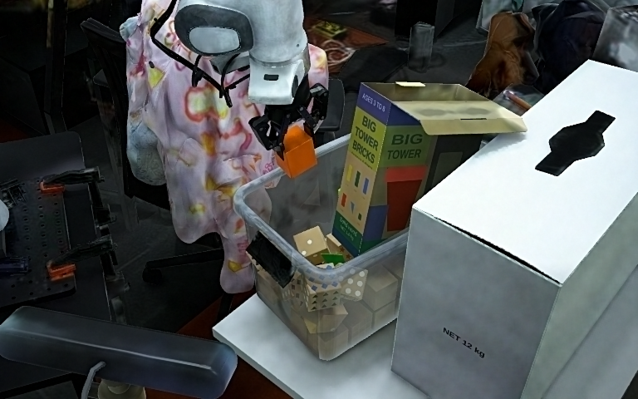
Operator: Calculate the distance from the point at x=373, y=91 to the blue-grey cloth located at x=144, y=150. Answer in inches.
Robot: Approximately 20.5 inches
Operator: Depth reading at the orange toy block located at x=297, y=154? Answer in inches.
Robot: Approximately 44.2 inches
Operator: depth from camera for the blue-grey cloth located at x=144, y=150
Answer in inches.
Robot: Approximately 53.6 inches
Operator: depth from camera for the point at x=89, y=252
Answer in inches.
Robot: Approximately 41.2 inches
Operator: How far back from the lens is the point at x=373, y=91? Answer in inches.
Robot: Approximately 43.8 inches
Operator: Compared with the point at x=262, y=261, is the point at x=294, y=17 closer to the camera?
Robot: Yes
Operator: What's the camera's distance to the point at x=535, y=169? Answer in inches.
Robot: Approximately 40.5 inches
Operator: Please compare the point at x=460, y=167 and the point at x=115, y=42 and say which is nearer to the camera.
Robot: The point at x=460, y=167
